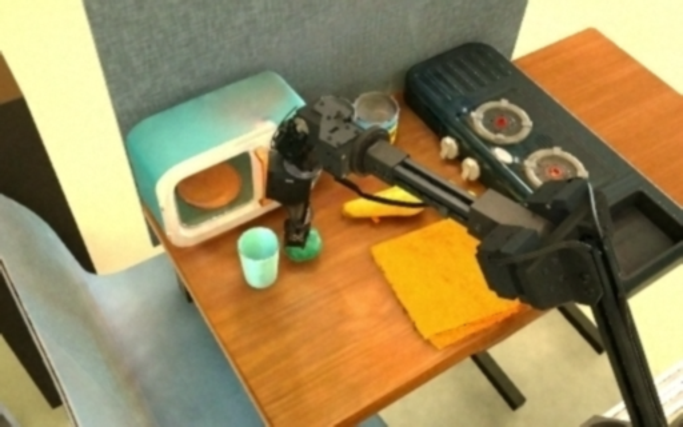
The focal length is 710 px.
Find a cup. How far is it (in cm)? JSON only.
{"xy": [251, 250], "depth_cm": 89.4}
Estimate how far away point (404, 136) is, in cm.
106.9
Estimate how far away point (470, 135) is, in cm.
101.7
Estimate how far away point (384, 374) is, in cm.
83.1
